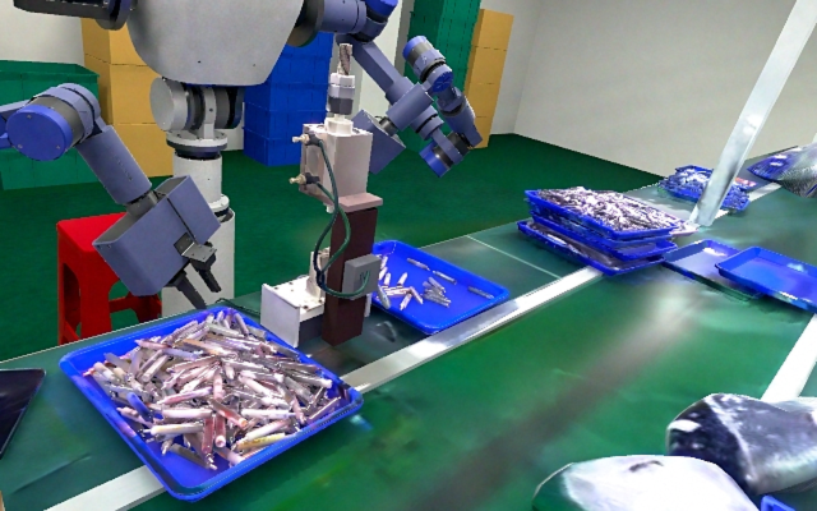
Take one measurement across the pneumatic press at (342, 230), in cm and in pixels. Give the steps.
Physical size ≈ 36.6 cm
Opposite edges: (325, 120), (358, 335)
Size in the image = √((358 - 325)² + (335 - 120)²) = 218 px
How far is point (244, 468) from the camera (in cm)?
59.3
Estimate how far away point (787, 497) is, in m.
0.739
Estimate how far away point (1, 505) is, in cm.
42.2
